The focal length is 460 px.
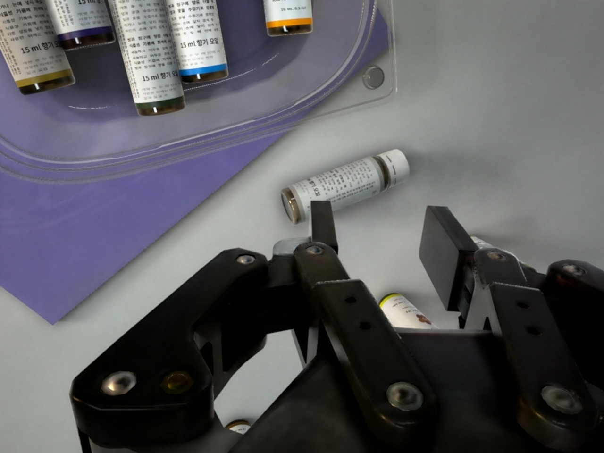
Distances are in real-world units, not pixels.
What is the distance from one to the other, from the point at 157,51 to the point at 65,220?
0.104 meters

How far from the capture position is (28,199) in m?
0.236

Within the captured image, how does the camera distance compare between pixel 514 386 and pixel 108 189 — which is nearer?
pixel 514 386

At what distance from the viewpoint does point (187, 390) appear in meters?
0.078

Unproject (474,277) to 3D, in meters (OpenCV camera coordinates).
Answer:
(0.046, 0.014, 0.123)

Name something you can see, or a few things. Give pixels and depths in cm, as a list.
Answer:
- bottle (158, 76): 21.3 cm

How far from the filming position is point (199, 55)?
21.6cm

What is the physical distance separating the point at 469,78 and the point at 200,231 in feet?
0.652

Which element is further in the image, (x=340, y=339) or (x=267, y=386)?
(x=267, y=386)

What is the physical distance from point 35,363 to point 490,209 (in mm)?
319

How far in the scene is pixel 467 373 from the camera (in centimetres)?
8.7

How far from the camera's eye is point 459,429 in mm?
76

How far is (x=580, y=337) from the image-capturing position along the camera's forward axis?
12.9 centimetres

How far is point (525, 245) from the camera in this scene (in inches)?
14.43

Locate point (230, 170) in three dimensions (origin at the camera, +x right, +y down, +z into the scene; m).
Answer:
(-0.041, -0.032, 0.265)

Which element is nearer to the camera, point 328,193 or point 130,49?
point 130,49

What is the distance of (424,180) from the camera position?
315 millimetres

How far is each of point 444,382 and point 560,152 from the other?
32.2 centimetres
